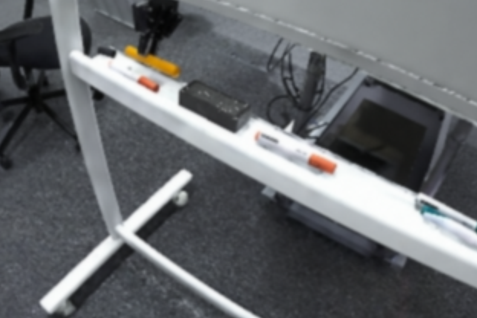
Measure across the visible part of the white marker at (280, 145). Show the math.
True span ≈ 9.4 cm
Endpoints: (255, 134), (310, 158)
Span in pixels = sqrt((310 - 255)^2 + (158 - 134)^2) = 60 px
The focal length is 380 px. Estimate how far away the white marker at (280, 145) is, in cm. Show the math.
Depth = focal length * true span / span in pixels = 380 * 9.4 / 60 = 59.5 cm
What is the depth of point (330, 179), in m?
0.558
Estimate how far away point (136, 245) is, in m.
1.054
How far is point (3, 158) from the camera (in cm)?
130.5
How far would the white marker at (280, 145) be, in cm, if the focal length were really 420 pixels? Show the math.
Depth = focal length * true span / span in pixels = 420 * 9.4 / 60 = 65.8 cm
